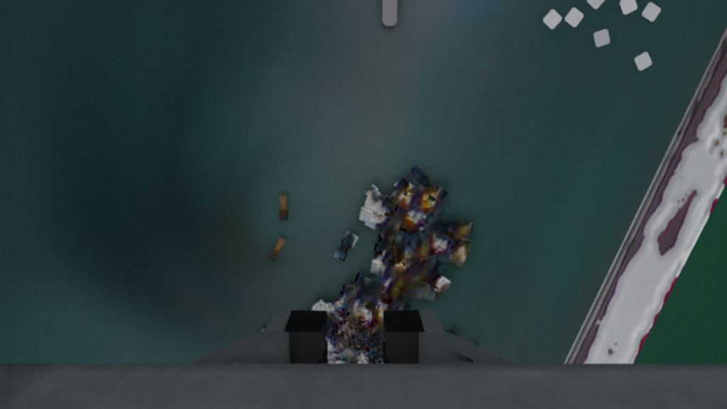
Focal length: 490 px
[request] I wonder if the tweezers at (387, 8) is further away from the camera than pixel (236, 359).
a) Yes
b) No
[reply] a) Yes
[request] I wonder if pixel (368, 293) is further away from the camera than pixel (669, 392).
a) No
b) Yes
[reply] b) Yes
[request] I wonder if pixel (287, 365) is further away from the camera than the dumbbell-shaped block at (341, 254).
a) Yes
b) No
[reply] b) No
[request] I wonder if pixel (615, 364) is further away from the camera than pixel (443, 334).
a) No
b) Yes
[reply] a) No
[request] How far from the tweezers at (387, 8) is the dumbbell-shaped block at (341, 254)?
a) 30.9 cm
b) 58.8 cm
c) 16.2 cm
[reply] c) 16.2 cm
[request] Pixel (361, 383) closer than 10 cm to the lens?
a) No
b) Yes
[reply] b) Yes
